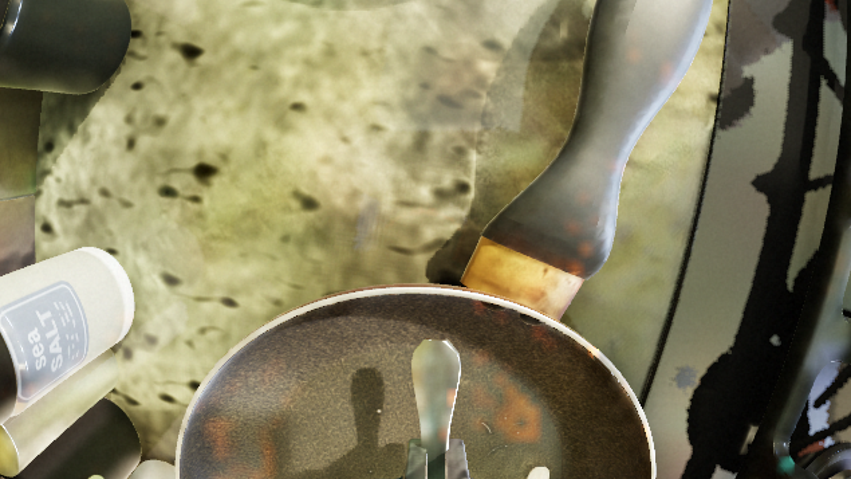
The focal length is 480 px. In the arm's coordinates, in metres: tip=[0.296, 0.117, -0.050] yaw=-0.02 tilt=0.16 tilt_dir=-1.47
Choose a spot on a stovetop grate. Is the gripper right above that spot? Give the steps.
Stovetop grate: pixel (771, 466)
Going straight down, the gripper lands at: (432, 413)
Error right in the picture ~ 0.157 m
Error up in the picture ~ -0.021 m
Picture right, in the arm's axes = (cos(yaw), sin(yaw)) = (cos(-0.02), sin(-0.02)) = (1.000, -0.020)
Picture up, in the arm's axes = (-sin(yaw), cos(yaw)) = (0.020, 1.000)
Move = error right * picture right + error up * picture up = 0.157 * (1.000, -0.020) + (-0.021) * (0.020, 1.000) = (0.157, -0.024) m
Target = tip + move = (0.296, 0.117) + (0.157, -0.024) = (0.453, 0.093) m
Distance to move = sqrt(0.157**2 + (-0.024)**2) = 0.159 m
Lined up (within 0.02 m)? 0.159 >= 0.02, so no
